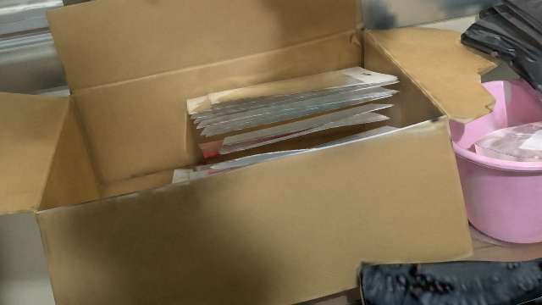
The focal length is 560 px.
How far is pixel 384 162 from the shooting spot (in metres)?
0.514

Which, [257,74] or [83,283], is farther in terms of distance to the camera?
[257,74]

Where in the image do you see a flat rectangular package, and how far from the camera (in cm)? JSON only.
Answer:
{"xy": [344, 81], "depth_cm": 66.1}

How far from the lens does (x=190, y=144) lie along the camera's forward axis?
30.81 inches

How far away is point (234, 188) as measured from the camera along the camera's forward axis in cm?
50.0

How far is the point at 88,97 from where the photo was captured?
0.727 meters

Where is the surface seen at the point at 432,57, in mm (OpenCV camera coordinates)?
(197, -116, 679)

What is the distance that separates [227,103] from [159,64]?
0.134m

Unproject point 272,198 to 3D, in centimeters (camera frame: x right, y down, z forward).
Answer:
(0.1, 4.2, 50.3)

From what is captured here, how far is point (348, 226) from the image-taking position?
51.0 cm

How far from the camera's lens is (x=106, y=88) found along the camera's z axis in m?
0.726

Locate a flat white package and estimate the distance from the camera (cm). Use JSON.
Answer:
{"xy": [175, 177], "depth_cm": 73.5}

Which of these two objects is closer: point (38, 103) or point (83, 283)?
point (83, 283)

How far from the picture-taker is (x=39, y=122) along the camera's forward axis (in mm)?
639

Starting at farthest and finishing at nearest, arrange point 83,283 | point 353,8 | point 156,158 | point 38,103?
point 156,158, point 353,8, point 38,103, point 83,283

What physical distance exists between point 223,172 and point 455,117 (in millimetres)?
228

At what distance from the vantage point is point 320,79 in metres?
0.708

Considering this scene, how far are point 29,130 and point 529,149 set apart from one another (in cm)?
53.1
